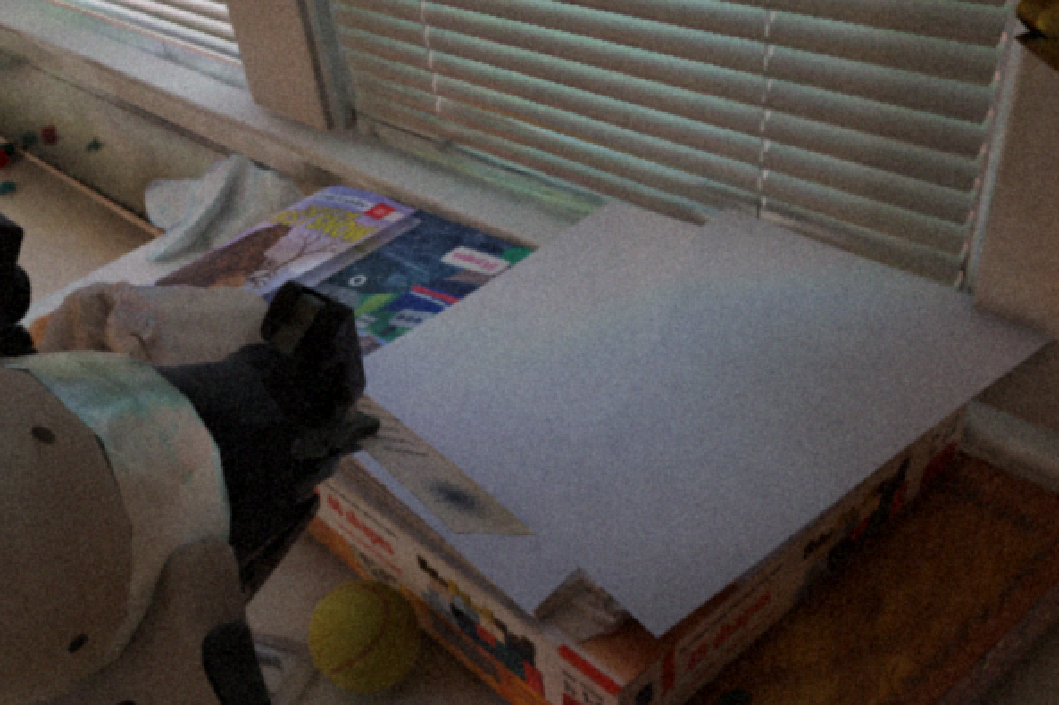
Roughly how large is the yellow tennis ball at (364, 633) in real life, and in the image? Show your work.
Real span ≈ 6.1 cm
Edges: (357, 692), (371, 580)
Span in pixels = √((371 − 357)² + (692 − 580)²) = 113 px
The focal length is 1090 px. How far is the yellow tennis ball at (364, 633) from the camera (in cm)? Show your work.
Distance = focal length × real span ÷ span in pixels = 1090 × 6.1 ÷ 113 = 58.8 cm
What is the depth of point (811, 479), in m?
0.510
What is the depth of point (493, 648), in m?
0.546
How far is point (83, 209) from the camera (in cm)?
165.1
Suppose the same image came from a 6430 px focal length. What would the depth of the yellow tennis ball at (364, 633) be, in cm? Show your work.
Distance = focal length × real span ÷ span in pixels = 6430 × 6.1 ÷ 113 = 347.1 cm
